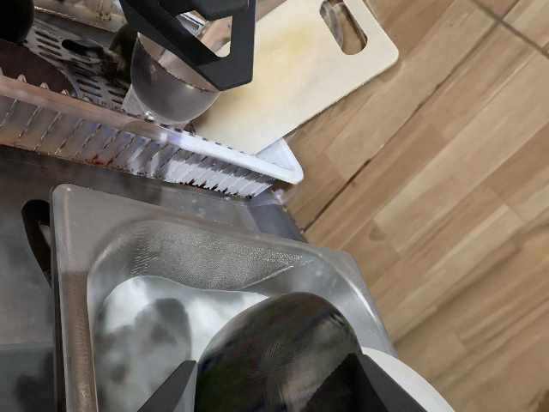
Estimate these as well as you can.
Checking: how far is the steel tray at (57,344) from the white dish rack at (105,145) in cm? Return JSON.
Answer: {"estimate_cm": 29.2}
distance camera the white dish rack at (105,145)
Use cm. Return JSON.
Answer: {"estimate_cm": 46.6}
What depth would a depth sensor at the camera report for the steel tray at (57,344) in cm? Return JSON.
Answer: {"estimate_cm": 21.0}
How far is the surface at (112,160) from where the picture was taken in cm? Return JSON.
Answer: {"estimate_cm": 48.8}
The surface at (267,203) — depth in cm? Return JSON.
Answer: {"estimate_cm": 66.8}
